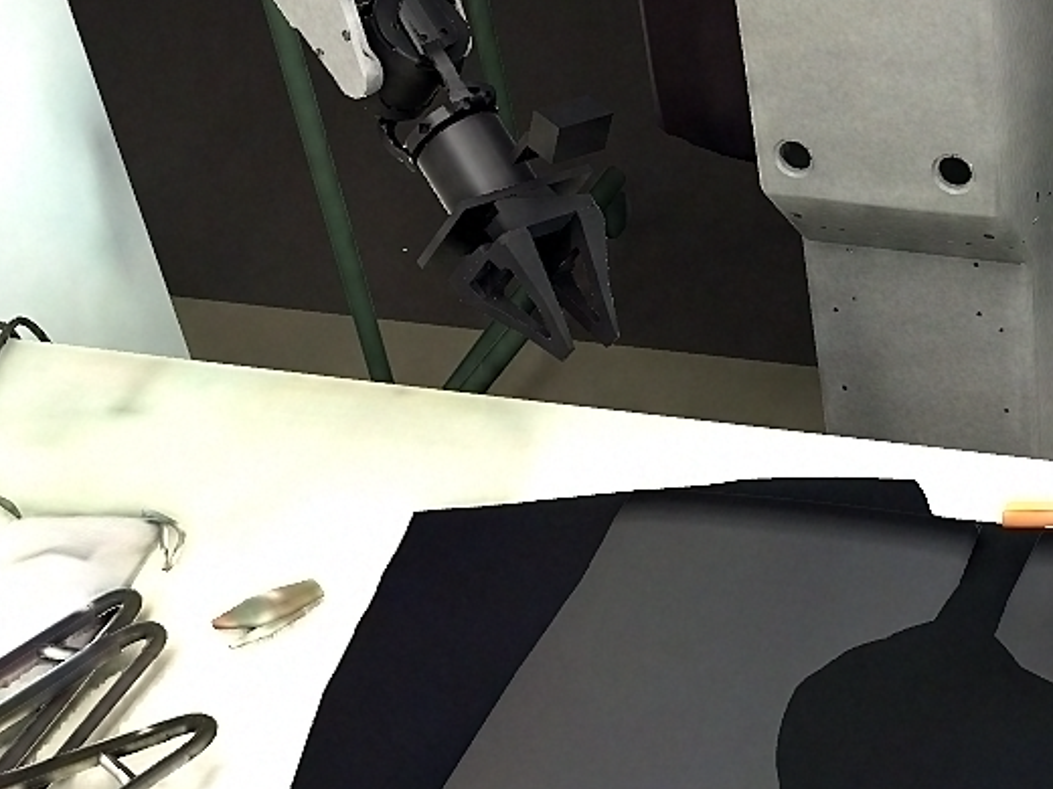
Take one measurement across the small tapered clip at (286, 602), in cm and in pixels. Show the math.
True size ≈ 6.3 cm
Endpoints: (233, 629), (319, 586)
Size in the image = √((319 − 233)² + (629 − 586)²) = 96 px
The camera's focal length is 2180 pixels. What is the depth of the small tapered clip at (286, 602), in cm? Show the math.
Depth = focal length × true size ÷ size in the image = 2180 × 6.3 ÷ 96 = 143.1 cm
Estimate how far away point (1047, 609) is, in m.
1.31
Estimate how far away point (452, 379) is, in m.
2.90
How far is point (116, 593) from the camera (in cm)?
146.8
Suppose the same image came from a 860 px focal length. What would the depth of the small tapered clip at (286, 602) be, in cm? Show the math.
Depth = focal length × true size ÷ size in the image = 860 × 6.3 ÷ 96 = 56.4 cm
